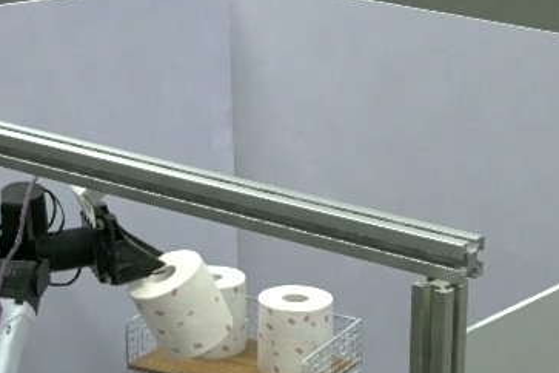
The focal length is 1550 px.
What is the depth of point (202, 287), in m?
2.169
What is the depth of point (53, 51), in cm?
230.4
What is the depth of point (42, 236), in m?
2.116
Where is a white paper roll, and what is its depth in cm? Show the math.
Pixel: (170, 316)
Endpoints: (160, 268), (208, 351)
Size in the image = √((208 - 160)² + (351 - 268)²) = 96 px
Real size ≈ 13.7 cm
Distance = focal length · real size / size in the image = 1550 · 13.7 / 96 = 221.2 cm
